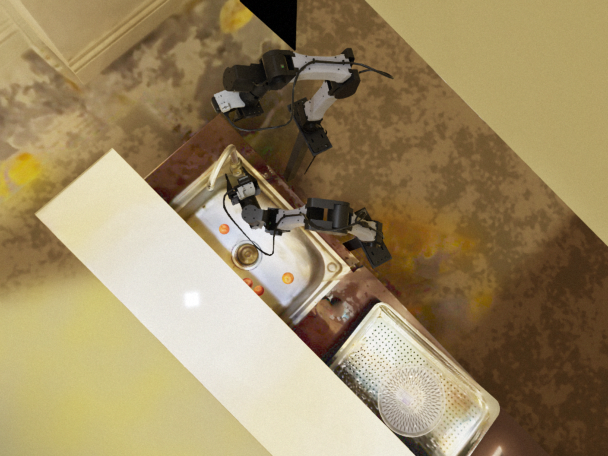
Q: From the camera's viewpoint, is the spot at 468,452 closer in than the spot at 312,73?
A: no
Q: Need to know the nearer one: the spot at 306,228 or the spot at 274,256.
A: the spot at 306,228
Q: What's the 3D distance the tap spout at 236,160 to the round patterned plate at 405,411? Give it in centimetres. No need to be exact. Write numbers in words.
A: one hundred three centimetres
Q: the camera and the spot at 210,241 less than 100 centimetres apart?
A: no
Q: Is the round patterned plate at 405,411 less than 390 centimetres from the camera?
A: yes
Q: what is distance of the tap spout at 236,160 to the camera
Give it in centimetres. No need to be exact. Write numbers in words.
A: one hundred fifty-three centimetres
